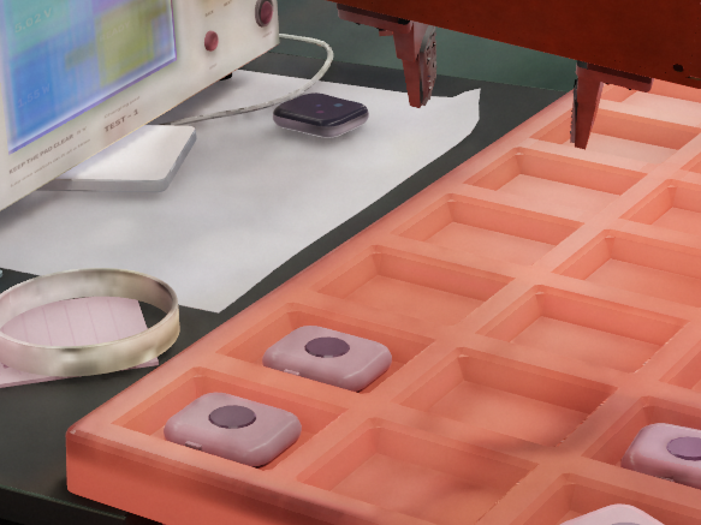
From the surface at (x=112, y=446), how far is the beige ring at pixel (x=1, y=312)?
17.8 centimeters
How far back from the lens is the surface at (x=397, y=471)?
82.4 centimeters
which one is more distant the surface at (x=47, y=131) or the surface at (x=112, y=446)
the surface at (x=47, y=131)
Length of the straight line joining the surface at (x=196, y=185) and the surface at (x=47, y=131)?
8.8 centimeters
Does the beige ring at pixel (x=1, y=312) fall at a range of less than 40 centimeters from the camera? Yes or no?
no
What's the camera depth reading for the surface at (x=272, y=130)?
120.6 centimeters
